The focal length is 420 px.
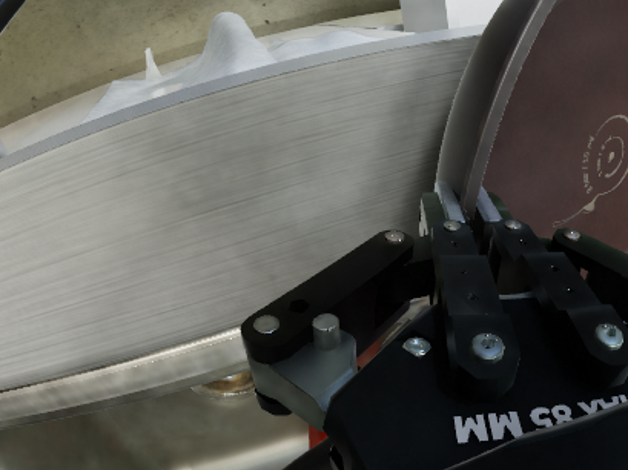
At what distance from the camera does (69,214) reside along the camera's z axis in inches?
6.35

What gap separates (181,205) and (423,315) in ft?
0.392

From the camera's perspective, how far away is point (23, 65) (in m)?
0.839

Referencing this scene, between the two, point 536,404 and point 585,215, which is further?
point 585,215

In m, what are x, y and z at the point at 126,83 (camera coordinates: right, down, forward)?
(-0.254, -0.194, 0.492)

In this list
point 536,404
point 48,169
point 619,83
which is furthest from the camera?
point 619,83

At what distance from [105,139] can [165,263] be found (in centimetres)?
6.2

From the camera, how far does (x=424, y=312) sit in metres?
0.093

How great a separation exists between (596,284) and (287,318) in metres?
0.087

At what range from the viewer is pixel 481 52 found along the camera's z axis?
5.39 inches

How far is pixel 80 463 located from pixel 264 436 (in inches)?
10.37

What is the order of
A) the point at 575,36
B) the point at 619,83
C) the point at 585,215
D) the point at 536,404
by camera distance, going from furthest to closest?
the point at 585,215 > the point at 619,83 > the point at 575,36 > the point at 536,404

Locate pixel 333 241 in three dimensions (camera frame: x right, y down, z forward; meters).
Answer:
(0.010, 0.003, 0.201)

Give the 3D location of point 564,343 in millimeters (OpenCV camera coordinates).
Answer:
(51, 24, 73)

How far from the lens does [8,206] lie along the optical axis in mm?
151

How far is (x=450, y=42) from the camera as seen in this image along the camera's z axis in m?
0.166

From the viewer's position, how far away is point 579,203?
22.7 centimetres

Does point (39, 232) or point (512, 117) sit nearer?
point (39, 232)

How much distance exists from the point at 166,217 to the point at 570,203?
22.9cm

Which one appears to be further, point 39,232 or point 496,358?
point 39,232

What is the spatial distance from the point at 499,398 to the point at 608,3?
228mm

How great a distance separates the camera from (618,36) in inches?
6.92

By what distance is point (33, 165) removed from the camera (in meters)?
0.147
